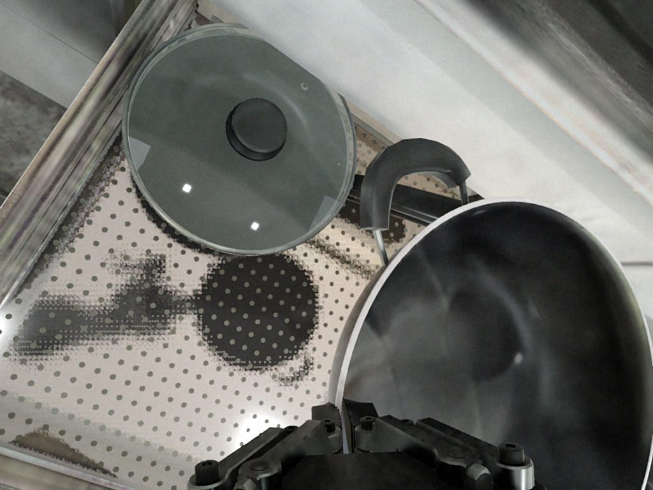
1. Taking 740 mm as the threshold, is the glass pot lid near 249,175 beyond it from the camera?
nope
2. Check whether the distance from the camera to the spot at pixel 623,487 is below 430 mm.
yep
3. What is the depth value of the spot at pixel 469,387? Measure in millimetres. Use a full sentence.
Seen from the camera, the spot at pixel 469,387 lies at a depth of 294 mm.
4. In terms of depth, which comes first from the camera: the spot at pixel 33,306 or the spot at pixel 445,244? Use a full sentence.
Of the spot at pixel 33,306 and the spot at pixel 445,244, the one in front from the camera's view is the spot at pixel 445,244.
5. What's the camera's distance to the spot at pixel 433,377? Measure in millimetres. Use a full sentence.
The spot at pixel 433,377 lies at roughly 283 mm from the camera.
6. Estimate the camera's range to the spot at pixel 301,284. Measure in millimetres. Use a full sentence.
In camera coordinates, the spot at pixel 301,284 has a depth of 496 mm.
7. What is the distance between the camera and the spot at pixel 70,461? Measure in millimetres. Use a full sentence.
From the lens, the spot at pixel 70,461 is about 404 mm away.
